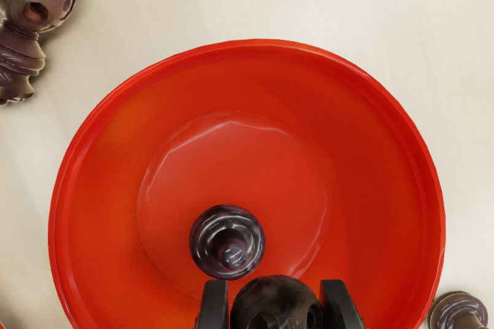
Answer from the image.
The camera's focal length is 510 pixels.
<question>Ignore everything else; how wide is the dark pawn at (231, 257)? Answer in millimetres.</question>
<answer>36</answer>
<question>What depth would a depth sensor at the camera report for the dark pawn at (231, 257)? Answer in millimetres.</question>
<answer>214</answer>
